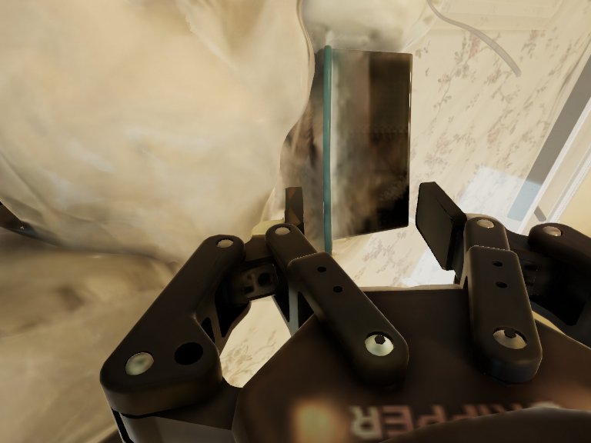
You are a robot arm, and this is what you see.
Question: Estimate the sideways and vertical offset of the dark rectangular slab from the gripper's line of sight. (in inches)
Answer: 0.4 in to the right; 0.7 in up

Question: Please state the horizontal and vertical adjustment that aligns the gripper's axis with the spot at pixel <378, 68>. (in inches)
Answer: 0.3 in to the right; 2.2 in up

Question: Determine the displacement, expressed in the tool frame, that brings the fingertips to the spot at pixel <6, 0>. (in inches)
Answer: 6.0 in to the left; 3.2 in up; 1.3 in forward

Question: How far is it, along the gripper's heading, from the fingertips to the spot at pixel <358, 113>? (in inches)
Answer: approx. 0.5 in

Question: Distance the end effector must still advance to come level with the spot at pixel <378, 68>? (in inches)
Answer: approx. 0.7 in

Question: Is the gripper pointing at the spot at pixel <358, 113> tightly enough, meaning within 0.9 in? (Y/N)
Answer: N

